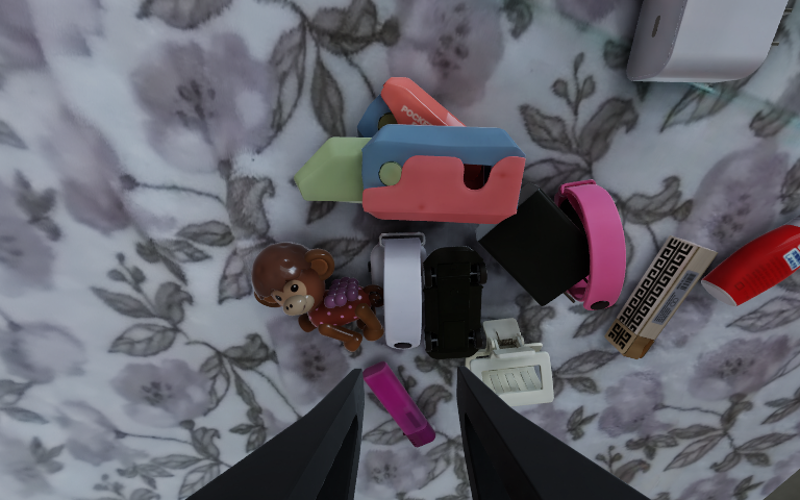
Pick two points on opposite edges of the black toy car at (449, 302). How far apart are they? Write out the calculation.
Physical size ≈ 3.3 cm
Edge pixels: (425, 302), (480, 302)
Size in pixels = 480 - 425 = 55 px
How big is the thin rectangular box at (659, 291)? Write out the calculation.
Physical size ≈ 8.0 cm
Edge pixels: (617, 350), (694, 243)
Size in pixels = √((694 - 617)² + (350 - 243)²) = 132 px
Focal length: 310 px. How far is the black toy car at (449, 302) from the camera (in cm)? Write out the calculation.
Distance from the camera = focal length · physical size / size in pixels = 310 · 3.3 / 55 = 18.6 cm
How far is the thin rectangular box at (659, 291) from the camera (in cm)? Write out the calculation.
Distance from the camera = focal length · physical size / size in pixels = 310 · 8.0 / 132 = 18.8 cm
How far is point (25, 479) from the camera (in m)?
0.266
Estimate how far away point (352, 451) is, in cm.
9.1
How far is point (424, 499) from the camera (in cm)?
28.7
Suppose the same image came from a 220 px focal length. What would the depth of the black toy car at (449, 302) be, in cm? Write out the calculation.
Distance from the camera = focal length · physical size / size in pixels = 220 · 3.3 / 55 = 13.2 cm
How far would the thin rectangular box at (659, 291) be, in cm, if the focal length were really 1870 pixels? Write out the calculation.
Distance from the camera = focal length · physical size / size in pixels = 1870 · 8.0 / 132 = 113.3 cm
